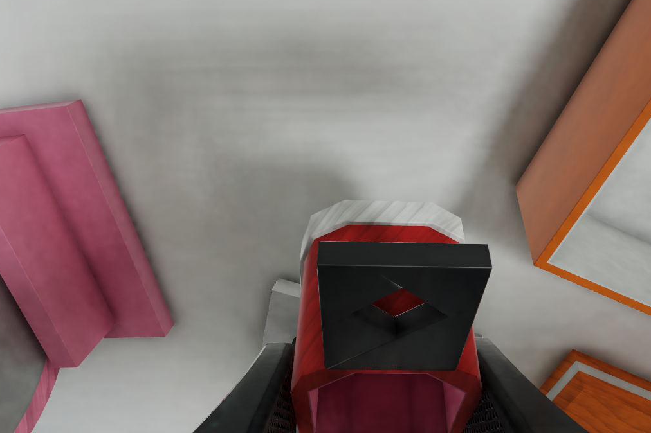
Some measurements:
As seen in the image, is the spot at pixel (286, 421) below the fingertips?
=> Yes.
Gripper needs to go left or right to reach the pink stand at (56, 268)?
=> Left.
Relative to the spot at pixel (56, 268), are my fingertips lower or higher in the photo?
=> Lower.
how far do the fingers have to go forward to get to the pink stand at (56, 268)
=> Approximately 3.0 in.
